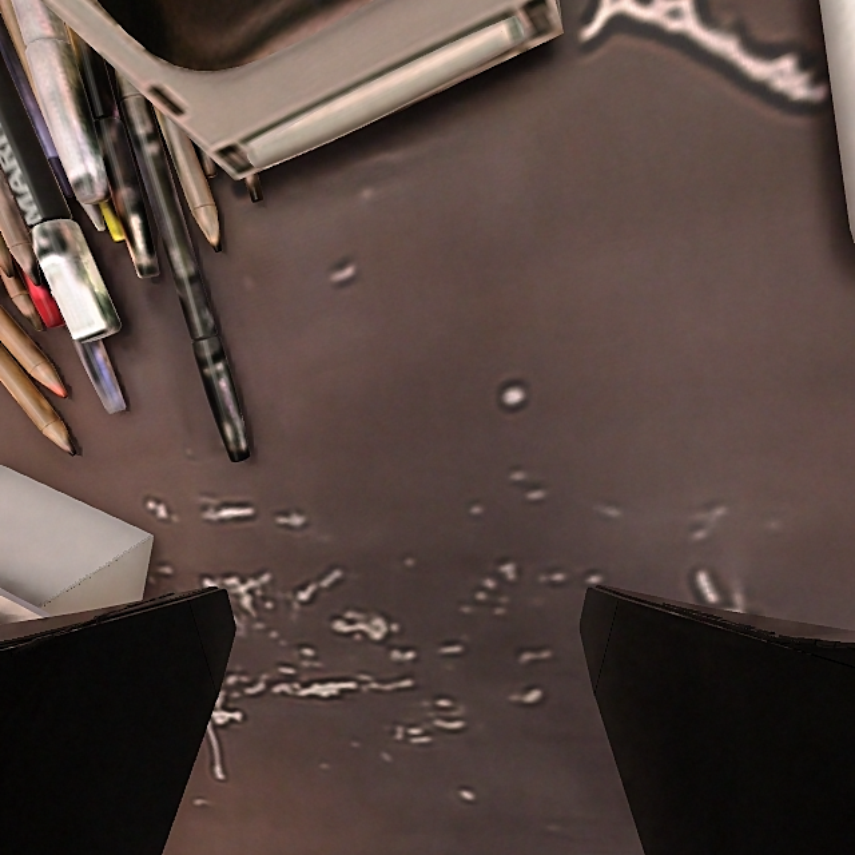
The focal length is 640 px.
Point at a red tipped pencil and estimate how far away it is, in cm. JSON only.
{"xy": [23, 353], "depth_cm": 25.3}
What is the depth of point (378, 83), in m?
0.176
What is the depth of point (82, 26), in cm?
14.9
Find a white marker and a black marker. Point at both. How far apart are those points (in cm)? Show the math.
White marker: pixel (44, 64), depth ~ 20.8 cm
Black marker: pixel (56, 239), depth ~ 22.2 cm
Gap in the image plane ~ 5.3 cm
Depth gap = 22.2 - 20.8 = 1.4 cm
Total distance = sqrt(gap in the image plane**2 + depth gap**2) = sqrt(5.3**2 + 1.4**2) = 5.5 cm
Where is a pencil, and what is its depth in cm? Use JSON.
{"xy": [194, 177], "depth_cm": 21.5}
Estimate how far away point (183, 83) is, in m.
0.167
